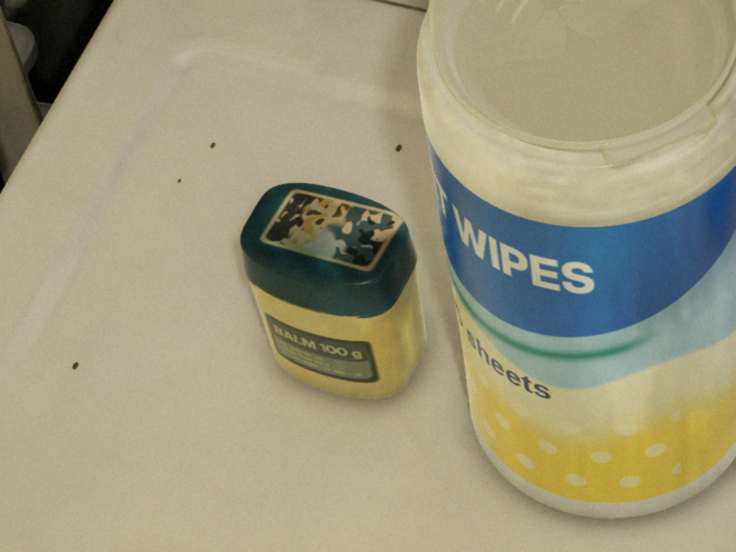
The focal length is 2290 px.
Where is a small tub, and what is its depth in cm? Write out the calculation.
Position in the image: (300, 336)
Opposite edges: (271, 344), (425, 329)
Size in pixels = √((425 - 271)² + (344 - 329)²) = 155 px
Real size ≈ 5.9 cm
Depth = focal length × real size / size in pixels = 2290 × 5.9 / 155 = 87.2 cm
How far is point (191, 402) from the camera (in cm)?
89.8
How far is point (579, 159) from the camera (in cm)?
67.6
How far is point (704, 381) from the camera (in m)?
0.79
